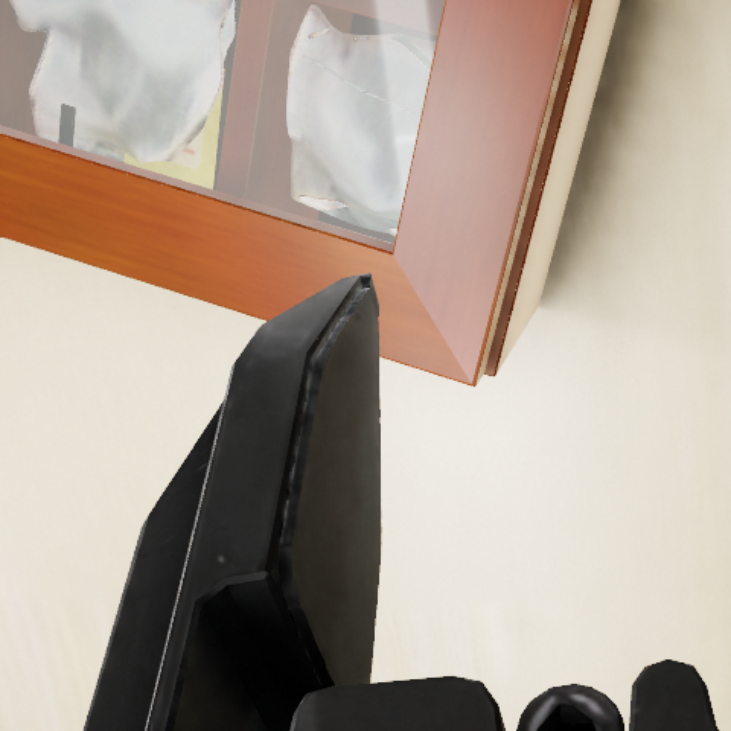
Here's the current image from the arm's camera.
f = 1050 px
Is the gripper to the left of pixel (174, 279) in the image? Reply YES or NO. Answer: NO
What's the fingertip-to-target distance if the target is pixel (538, 226)? Answer in cm. Answer: Something like 8.6 cm.
How far ahead of the fingertips is pixel (174, 279), measured along the gripper's pointing direction? Answer in cm. Answer: 7.1 cm or so.
